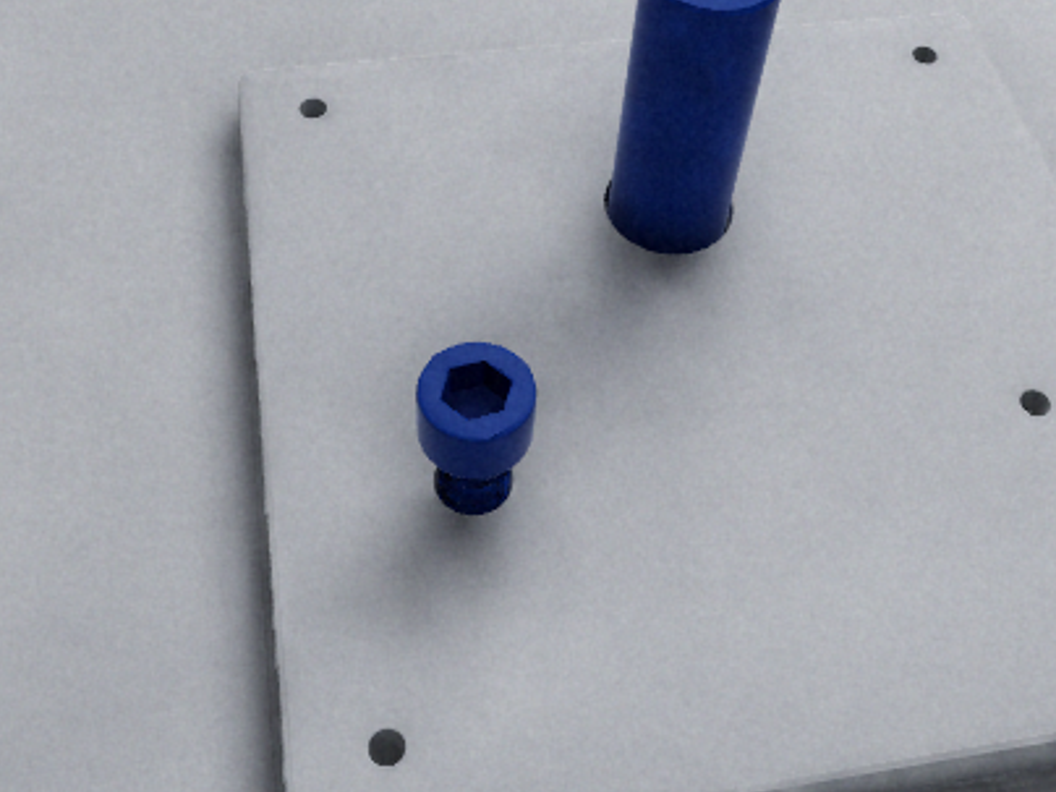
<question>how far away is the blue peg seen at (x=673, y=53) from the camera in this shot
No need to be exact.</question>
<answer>16cm.</answer>
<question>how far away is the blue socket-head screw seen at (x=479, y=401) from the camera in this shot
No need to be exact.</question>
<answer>15cm.</answer>
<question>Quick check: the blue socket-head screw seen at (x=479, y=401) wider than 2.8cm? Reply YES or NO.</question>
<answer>NO.</answer>
